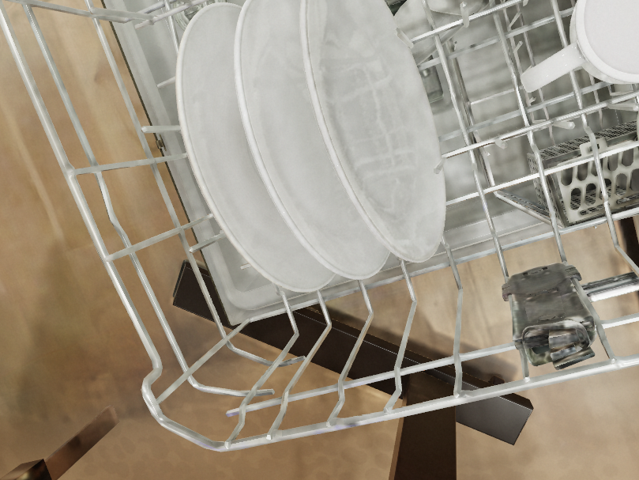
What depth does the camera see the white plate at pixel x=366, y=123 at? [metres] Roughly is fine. 0.41 metres
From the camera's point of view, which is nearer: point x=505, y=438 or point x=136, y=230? point x=505, y=438
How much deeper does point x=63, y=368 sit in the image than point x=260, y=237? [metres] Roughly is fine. 0.92 metres
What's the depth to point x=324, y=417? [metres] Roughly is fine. 1.23 metres
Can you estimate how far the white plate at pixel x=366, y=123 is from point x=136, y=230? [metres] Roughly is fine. 0.91 metres
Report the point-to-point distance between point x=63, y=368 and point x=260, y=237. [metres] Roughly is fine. 1.08 metres
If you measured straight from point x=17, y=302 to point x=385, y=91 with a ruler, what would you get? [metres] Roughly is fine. 1.12 metres
